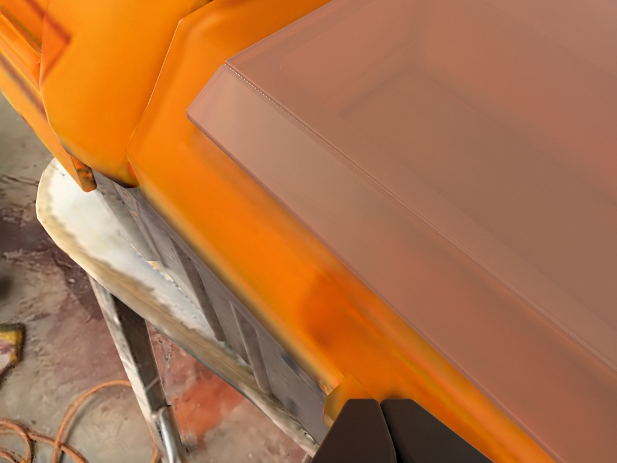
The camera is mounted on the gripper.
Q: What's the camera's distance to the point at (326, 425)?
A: 3.7 in.
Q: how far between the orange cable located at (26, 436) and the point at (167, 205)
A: 36.5 in.
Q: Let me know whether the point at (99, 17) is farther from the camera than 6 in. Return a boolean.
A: False
